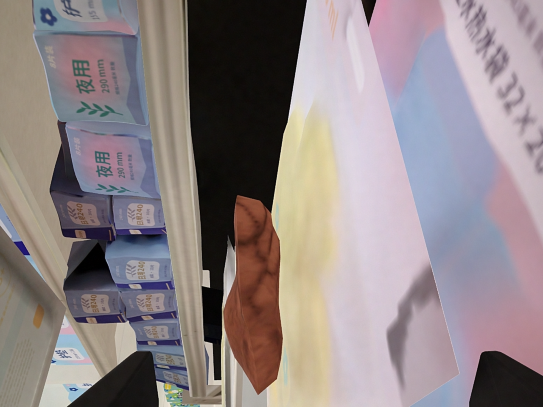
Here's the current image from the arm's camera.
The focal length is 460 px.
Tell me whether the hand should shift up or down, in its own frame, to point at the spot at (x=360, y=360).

down

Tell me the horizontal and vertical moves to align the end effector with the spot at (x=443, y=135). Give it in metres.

0.048 m to the right and 0.021 m up

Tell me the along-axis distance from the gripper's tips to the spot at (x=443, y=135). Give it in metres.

0.084 m

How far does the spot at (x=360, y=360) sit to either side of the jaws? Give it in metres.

0.016 m to the right

